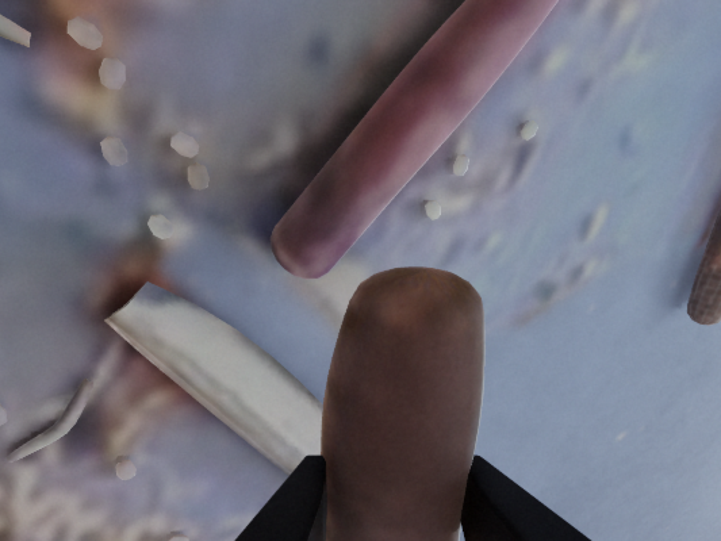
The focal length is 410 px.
Between the reddish-pink cob located at 479,41 and the spot at pixel 299,419, the one lying at greater depth is the spot at pixel 299,419.
From the camera's viewpoint, the farther of the bare cob located at 429,355 and the spot at pixel 309,401 is the spot at pixel 309,401.
Between the dry husk strip located at 158,321 and the spot at pixel 468,419, the one lying at greater depth is the dry husk strip located at 158,321.
Looking at the spot at pixel 303,434 and the spot at pixel 298,229, the camera sits closer to the spot at pixel 298,229.
From the viewpoint of this photo, the spot at pixel 313,474 is 7.3 cm away.
The spot at pixel 307,498 appears at a camera distance of 6.5 cm.
